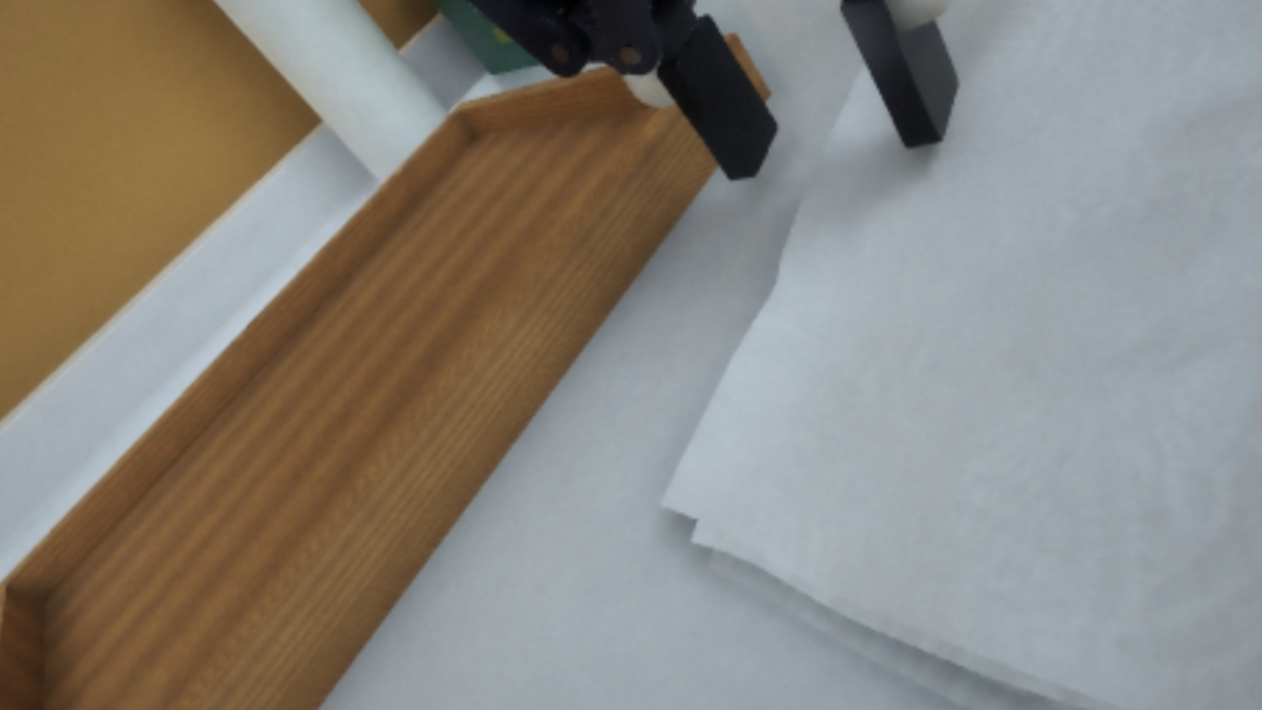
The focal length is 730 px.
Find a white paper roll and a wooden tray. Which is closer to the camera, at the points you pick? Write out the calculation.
White paper roll: at (325, 62), depth ≈ 39.2 cm
Wooden tray: at (284, 633), depth ≈ 16.0 cm
Compare the depths: 16.0 < 39.2
Closer to the camera: wooden tray
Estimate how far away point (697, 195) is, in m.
0.224
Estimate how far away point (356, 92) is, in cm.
40.1
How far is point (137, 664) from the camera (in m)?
0.212
